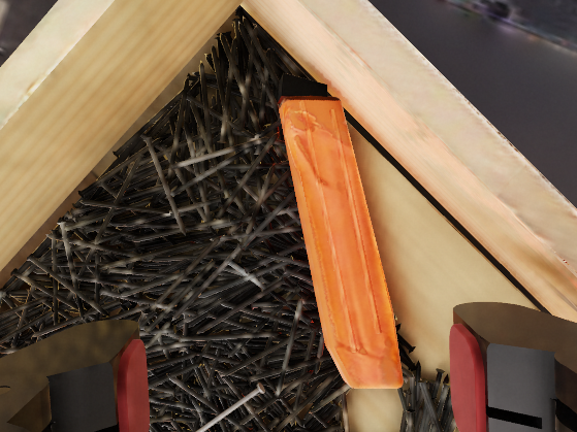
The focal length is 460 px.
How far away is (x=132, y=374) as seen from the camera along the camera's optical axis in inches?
5.15

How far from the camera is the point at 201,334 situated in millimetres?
220

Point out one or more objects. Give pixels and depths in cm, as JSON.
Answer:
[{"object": "orange utility knife", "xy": [360, 364], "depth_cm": 19.6}]

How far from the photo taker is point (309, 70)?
8.76 inches

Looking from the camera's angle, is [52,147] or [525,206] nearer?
[525,206]

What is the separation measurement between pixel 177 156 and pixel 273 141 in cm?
4.8

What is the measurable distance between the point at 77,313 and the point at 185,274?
6.2cm

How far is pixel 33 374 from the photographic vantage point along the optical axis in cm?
10.8

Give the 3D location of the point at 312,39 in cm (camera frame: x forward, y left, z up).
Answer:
(16.6, -0.9, 6.4)

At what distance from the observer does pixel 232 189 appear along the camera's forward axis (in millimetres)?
220

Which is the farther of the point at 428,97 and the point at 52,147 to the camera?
the point at 52,147

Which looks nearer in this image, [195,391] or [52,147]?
[52,147]

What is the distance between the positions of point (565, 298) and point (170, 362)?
17.3 cm

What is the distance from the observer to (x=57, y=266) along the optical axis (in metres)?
0.222

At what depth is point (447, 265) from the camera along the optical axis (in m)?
0.215

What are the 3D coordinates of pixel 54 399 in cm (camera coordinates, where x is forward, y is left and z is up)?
(11.2, 5.8, -4.6)

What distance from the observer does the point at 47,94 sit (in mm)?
142

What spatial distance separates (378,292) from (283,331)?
0.051 m
